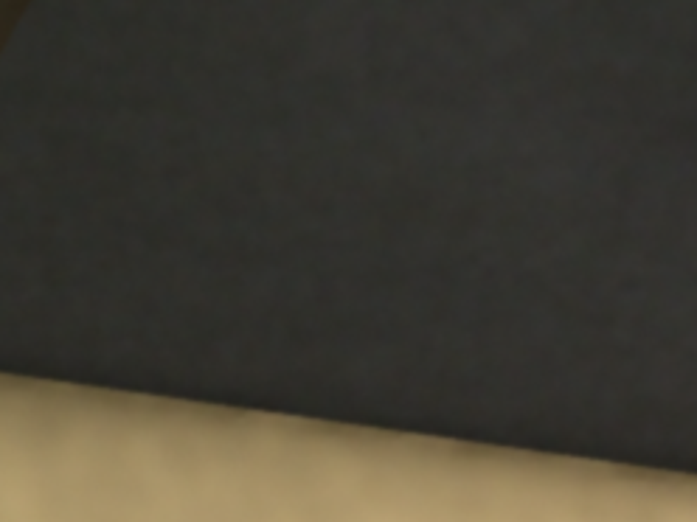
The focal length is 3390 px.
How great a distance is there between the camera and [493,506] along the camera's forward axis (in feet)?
1.55

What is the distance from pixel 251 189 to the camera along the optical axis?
421 mm

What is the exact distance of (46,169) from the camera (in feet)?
1.35

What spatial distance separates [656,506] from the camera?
48.8 centimetres

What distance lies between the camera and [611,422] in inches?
18.78

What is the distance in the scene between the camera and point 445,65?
40.9 cm

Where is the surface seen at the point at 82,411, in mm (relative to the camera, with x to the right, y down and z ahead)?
(-35, 20, 449)

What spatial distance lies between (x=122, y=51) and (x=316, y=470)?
8.6cm

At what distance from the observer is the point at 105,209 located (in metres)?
0.42

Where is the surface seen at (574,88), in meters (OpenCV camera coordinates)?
(0.028, -0.021, 0.416)

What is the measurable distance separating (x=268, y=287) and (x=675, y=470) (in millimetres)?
82

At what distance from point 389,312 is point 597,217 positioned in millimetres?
31

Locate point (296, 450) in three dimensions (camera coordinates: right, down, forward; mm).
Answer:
(-7, 26, 462)

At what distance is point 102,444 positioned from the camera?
44.7cm

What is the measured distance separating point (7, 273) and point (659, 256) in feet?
0.28

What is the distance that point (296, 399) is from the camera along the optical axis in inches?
18.09
